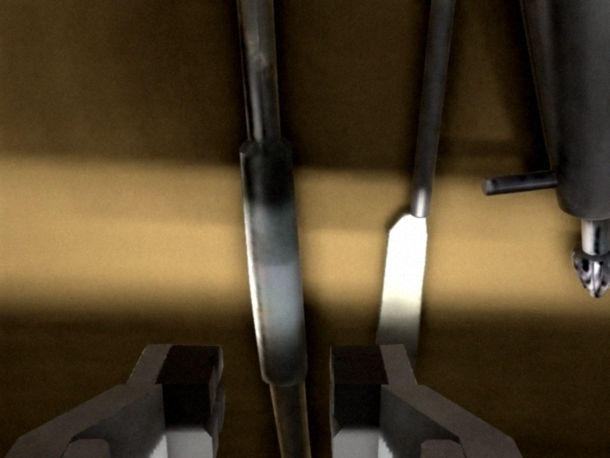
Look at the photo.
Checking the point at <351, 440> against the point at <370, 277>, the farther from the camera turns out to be the point at <370, 277>.
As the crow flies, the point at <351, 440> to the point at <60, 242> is 105 mm.
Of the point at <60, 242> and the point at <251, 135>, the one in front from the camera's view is the point at <251, 135>.
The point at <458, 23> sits 138 mm from the camera.
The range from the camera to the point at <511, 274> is 166 mm.
